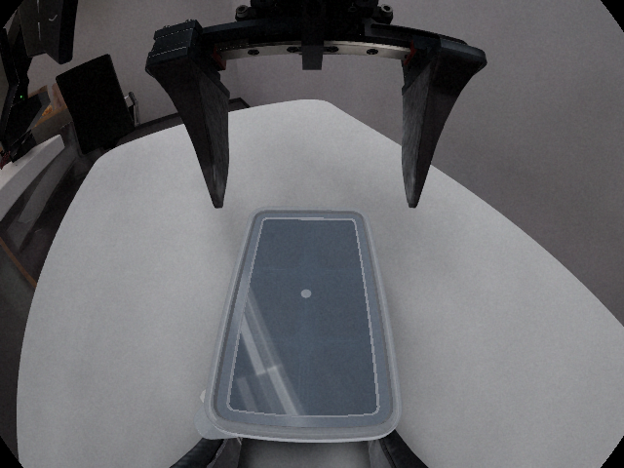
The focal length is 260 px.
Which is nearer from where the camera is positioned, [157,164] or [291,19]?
[291,19]

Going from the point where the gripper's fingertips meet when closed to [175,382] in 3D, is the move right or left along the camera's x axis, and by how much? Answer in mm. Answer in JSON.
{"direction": "left", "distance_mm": 65}

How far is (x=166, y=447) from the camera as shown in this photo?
0.075 metres

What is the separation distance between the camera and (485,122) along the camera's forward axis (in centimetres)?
42.4

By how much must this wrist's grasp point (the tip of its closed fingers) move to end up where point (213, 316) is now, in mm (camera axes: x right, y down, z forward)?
(-52, -29, 41)

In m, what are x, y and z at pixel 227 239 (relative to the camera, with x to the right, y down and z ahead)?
(-0.060, 0.004, 0.176)

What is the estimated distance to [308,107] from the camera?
0.427m

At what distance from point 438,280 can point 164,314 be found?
0.169 metres

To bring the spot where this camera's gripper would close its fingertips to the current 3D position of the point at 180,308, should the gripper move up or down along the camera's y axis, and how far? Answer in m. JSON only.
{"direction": "up", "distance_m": 0.031}

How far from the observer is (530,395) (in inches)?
3.24

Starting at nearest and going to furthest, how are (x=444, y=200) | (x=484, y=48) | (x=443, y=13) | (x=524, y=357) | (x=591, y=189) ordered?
1. (x=524, y=357)
2. (x=444, y=200)
3. (x=591, y=189)
4. (x=484, y=48)
5. (x=443, y=13)

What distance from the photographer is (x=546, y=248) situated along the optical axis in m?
0.364

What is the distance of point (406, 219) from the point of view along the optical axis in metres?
0.190

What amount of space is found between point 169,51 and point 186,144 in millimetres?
270

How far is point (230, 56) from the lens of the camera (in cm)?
10.6

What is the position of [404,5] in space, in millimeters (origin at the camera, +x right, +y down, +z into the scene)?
(244, -607, 455)

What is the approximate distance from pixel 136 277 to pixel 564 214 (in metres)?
0.620

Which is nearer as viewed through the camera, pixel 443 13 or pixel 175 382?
pixel 175 382

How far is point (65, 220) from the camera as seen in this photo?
0.202 metres

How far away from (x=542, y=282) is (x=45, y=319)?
1.259 feet

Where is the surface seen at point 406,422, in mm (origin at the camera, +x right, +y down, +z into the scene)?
(42, 84, 87)

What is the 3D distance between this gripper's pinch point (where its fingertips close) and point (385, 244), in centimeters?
11.9

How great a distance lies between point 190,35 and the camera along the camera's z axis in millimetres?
81

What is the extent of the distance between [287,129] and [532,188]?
18.72 inches

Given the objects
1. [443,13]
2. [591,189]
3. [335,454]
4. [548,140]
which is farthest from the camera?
[443,13]

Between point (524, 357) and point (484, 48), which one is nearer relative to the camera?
point (524, 357)

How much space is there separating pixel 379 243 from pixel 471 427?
0.422 feet
